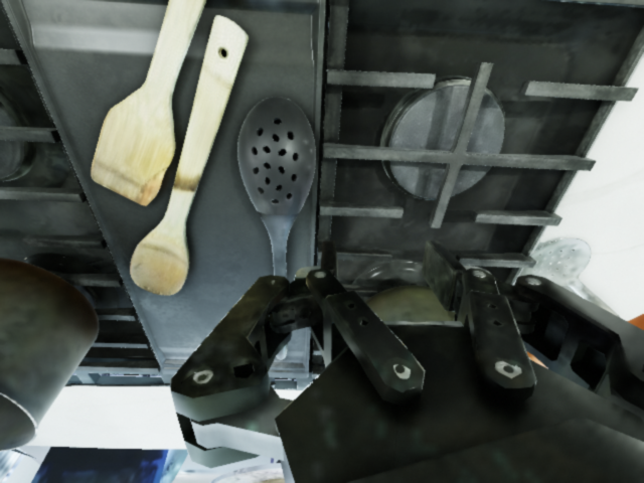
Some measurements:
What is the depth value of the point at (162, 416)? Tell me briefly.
Depth: 60.5 centimeters.

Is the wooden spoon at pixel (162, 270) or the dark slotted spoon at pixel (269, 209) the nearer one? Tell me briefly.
The dark slotted spoon, it seems.

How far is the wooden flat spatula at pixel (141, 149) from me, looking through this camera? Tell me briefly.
It's 25.9 centimeters away.

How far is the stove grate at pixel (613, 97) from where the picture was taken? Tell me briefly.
I'd say 23.6 centimeters.

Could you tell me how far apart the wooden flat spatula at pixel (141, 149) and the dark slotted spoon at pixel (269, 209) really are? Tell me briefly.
Straight line: 12.6 centimeters.

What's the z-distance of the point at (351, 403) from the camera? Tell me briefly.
Roughly 6.9 centimeters from the viewpoint.

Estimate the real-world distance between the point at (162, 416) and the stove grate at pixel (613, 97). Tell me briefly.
Straight line: 83.5 centimeters.

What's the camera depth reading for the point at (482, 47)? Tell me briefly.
Approximately 26.4 centimeters.

